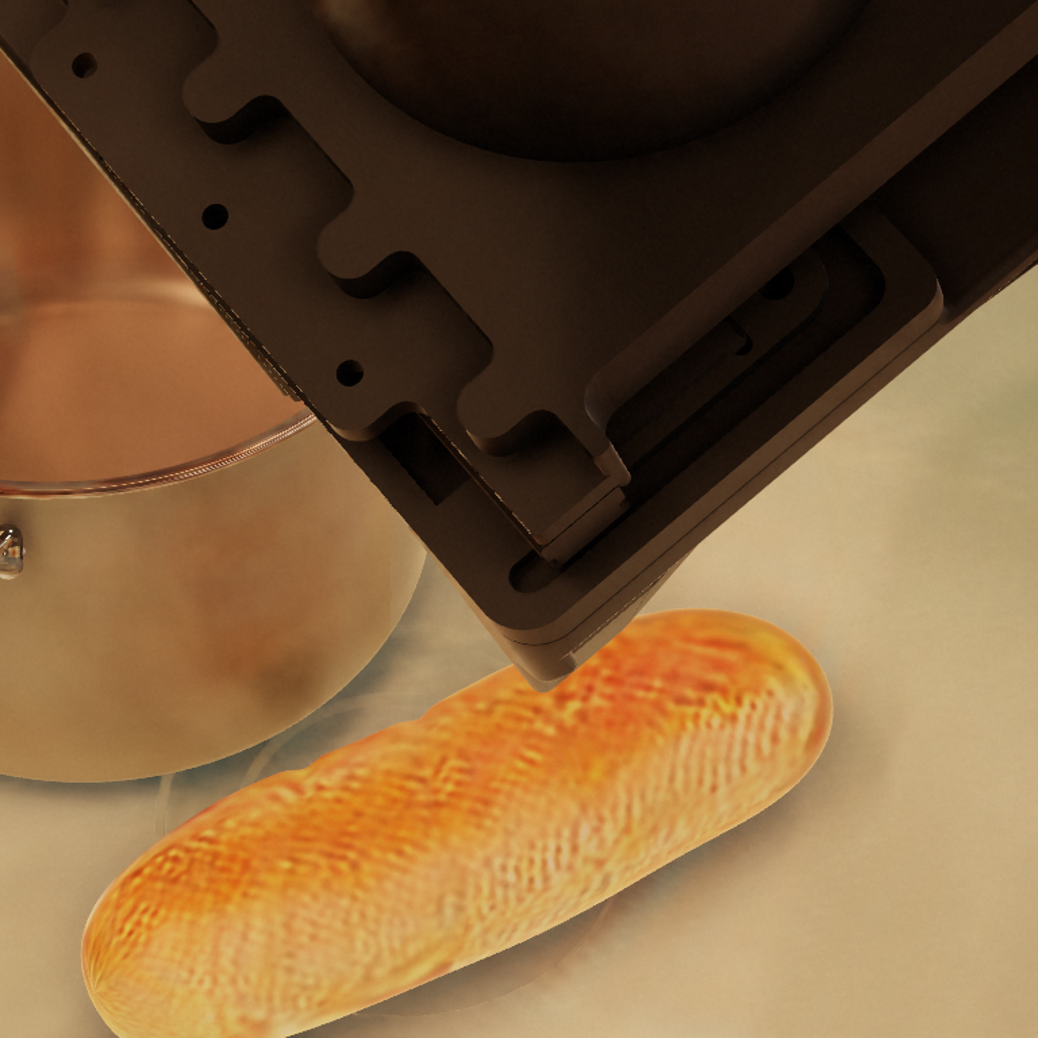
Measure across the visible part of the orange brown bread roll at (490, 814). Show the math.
True span ≈ 10.3 cm
Edge pixels: (90, 999), (818, 663)
Apparent span = sqrt((818 - 90)^2 + (999 - 663)^2) = 802 px
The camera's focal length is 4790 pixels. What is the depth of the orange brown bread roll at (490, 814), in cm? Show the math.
Distance = focal length * true span / apparent span = 4790 * 10.3 / 802 = 61.5 cm
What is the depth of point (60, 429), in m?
0.664
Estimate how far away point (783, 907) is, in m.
0.614
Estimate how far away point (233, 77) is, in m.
0.427
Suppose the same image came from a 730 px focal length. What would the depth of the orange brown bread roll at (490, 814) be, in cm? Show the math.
Distance = focal length * true span / apparent span = 730 * 10.3 / 802 = 9.4 cm
